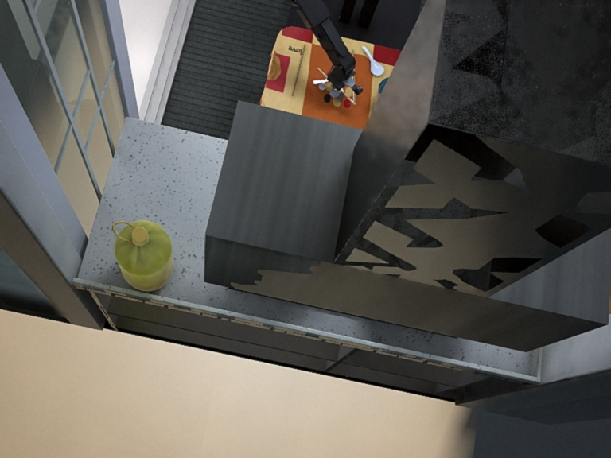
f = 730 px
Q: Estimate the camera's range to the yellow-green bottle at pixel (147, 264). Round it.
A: ~2.1 metres
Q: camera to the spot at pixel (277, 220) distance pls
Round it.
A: ~1.6 metres
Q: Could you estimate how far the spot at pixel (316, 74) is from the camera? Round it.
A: ~3.0 metres
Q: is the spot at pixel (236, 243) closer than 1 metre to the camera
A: no
